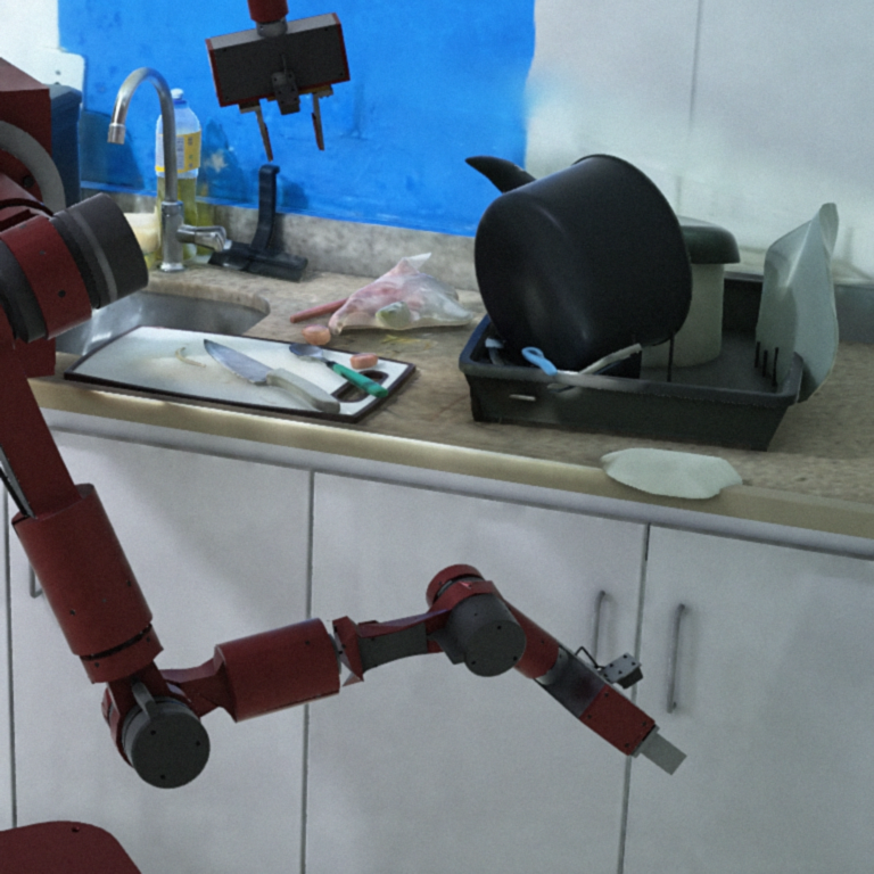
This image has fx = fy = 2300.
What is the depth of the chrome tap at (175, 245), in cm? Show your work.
Actual size ≈ 9.7 cm
Endpoints: (174, 272), (179, 201)
Size in the image = sqrt((179 - 174)^2 + (272 - 201)^2) = 71 px
Distance = focal length * actual size / size in the image = 2300 * 9.7 / 71 = 314.2 cm
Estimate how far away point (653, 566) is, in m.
2.522
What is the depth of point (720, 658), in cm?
253.2
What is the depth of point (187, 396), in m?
2.634
